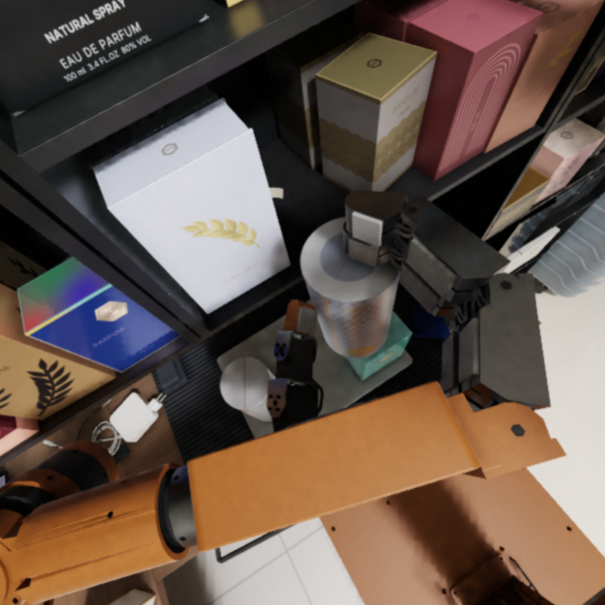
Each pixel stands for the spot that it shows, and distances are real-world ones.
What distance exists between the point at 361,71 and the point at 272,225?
0.621 feet

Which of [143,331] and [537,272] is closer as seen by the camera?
[143,331]

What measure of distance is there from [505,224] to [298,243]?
1.750 ft

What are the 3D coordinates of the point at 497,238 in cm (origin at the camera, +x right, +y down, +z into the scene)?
(49.5, -17.0, 88.3)

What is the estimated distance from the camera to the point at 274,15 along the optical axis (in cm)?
17.9

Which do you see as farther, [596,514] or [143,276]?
[596,514]

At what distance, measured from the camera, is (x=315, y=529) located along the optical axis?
1.244 metres

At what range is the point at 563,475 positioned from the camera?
1.252 metres

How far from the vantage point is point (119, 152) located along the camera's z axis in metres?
0.257

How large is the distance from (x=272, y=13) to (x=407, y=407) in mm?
224

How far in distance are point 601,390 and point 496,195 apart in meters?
1.178

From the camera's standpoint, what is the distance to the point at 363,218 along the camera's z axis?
203mm

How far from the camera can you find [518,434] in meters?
0.146

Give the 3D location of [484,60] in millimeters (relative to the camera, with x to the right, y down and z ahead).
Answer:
(176, -240, 329)

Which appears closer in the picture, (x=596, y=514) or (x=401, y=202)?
(x=401, y=202)

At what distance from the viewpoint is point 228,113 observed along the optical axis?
25.8 cm

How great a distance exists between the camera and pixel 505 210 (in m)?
0.659

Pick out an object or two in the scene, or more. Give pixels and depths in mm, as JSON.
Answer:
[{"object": "peach box", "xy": [556, 32], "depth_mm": 351}, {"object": "white box", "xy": [181, 179], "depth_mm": 243}, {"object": "rose pink box", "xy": [468, 41], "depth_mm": 321}]
